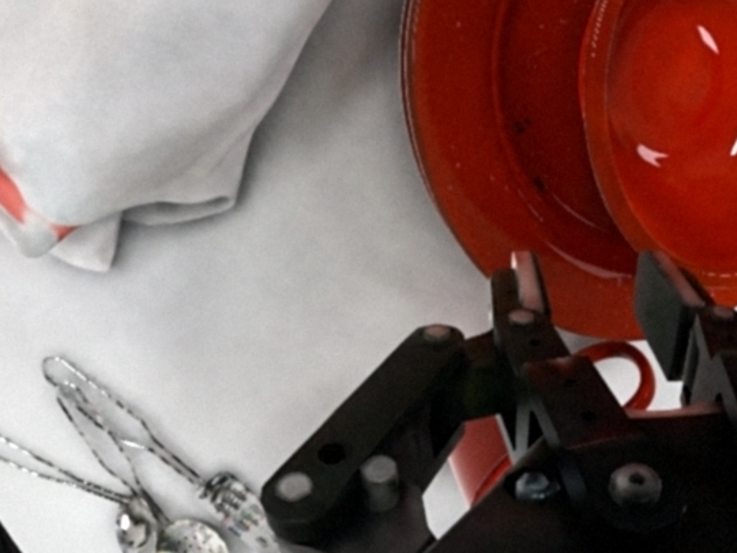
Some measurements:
- Could you check which is nearer to the camera, the point at x=582, y=300 or the small metal ladle at pixel x=139, y=519?
[A] the small metal ladle at pixel x=139, y=519 [B] the point at x=582, y=300
- B
- What's the range from the camera to the point at x=364, y=523?
[A] 51 mm [B] 19 mm [C] 83 mm [D] 31 mm
- C
- which one closer to camera, the utensil at pixel x=252, y=501 or the red bowl at pixel x=692, y=104?
[A] the utensil [B] the red bowl
- B
- From this vantage point, how far off is the point at x=394, y=523?
[A] 82 mm [B] 12 mm [C] 43 mm [D] 23 mm
- A
